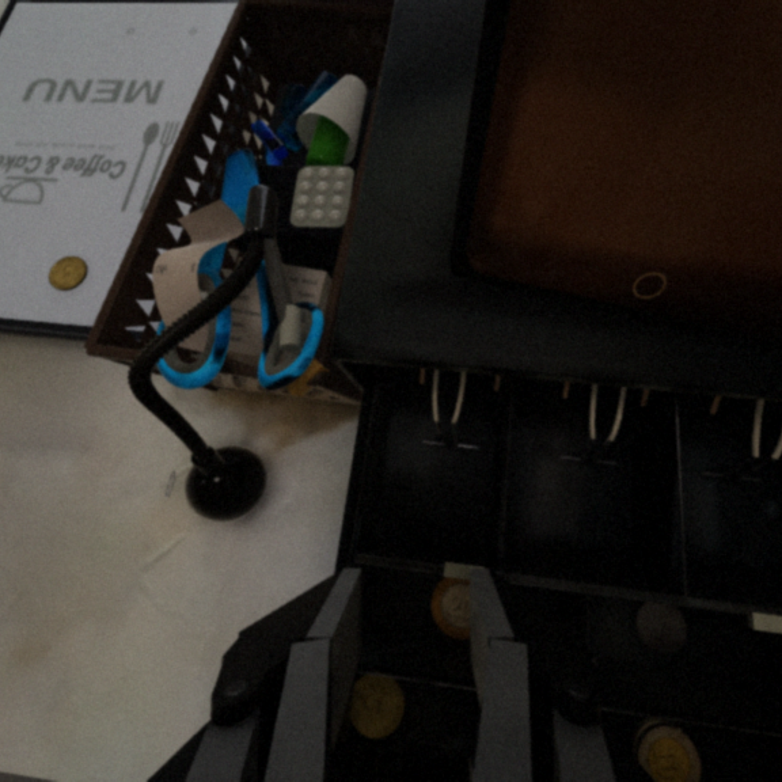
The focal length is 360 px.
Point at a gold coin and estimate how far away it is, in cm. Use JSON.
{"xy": [378, 717], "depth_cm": 16.6}
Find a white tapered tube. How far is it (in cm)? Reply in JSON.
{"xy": [346, 95], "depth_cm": 23.0}
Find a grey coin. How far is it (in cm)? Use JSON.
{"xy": [656, 627], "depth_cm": 17.0}
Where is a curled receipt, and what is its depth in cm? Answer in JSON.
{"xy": [183, 292], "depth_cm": 17.0}
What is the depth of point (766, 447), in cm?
19.0
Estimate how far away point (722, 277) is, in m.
0.125
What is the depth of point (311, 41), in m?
0.245
